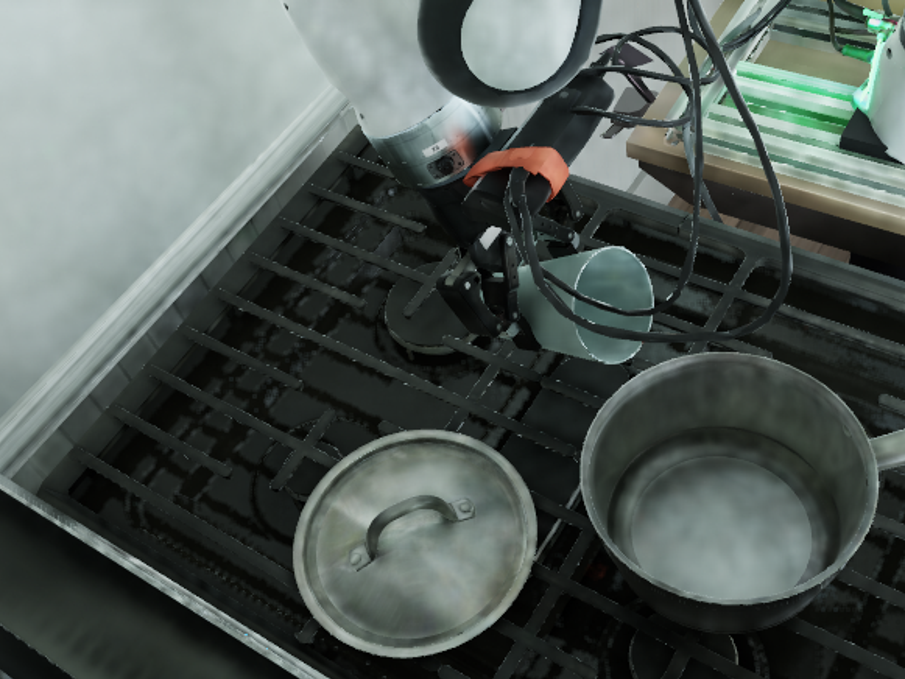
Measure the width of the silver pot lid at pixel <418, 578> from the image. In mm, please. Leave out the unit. 195
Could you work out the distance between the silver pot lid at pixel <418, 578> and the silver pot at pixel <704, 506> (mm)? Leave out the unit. 225
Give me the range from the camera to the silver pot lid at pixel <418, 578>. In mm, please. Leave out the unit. 797
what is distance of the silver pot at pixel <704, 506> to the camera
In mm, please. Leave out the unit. 796
